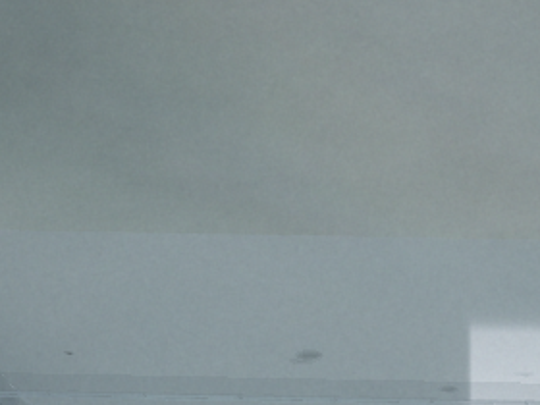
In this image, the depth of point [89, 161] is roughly 23.5 cm.
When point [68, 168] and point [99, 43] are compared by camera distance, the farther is point [68, 168].
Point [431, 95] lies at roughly 21.1 cm from the camera.
